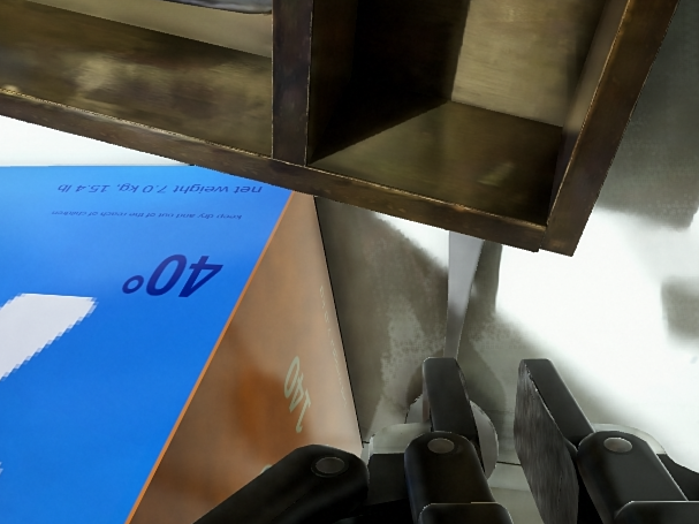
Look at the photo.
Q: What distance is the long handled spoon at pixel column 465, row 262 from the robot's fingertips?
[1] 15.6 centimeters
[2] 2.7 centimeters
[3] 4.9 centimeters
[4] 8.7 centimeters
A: [4]
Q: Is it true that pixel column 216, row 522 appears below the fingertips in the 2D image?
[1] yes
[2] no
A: [1]
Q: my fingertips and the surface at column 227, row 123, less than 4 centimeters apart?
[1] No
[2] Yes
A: [1]
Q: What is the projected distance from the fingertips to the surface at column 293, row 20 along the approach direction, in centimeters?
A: 1.5 centimeters
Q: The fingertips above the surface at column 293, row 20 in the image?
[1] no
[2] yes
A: [1]
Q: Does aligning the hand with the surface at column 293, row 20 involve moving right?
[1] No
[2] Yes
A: [1]
